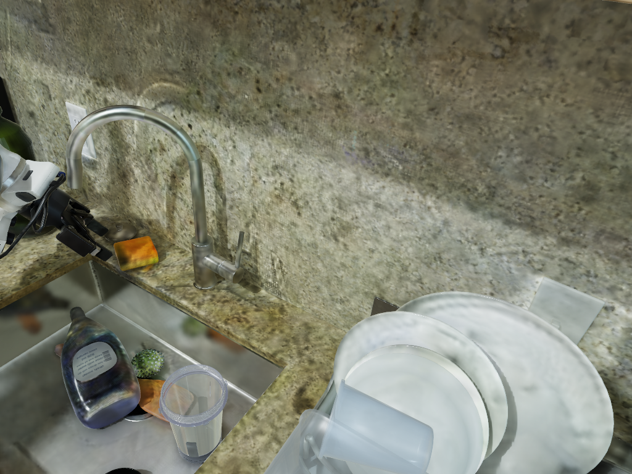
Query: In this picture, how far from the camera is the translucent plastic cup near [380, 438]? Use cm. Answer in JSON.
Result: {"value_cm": 37.8}
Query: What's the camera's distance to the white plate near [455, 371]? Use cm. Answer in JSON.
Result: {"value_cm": 51.0}
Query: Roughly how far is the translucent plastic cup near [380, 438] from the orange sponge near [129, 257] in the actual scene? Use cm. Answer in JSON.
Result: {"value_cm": 69.3}
